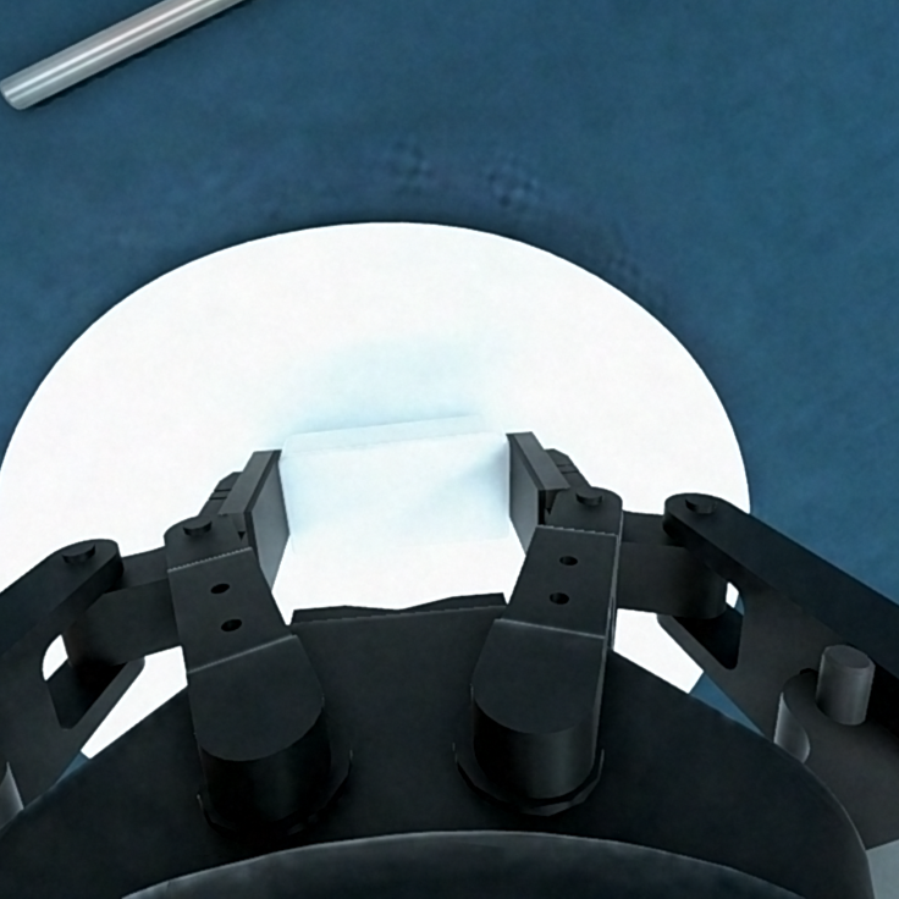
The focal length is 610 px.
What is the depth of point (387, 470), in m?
0.148
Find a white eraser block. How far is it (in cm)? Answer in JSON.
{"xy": [342, 509], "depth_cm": 15.1}
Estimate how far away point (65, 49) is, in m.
0.128
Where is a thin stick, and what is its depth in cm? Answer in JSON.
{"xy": [106, 47], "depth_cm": 12.7}
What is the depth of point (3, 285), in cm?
14.8
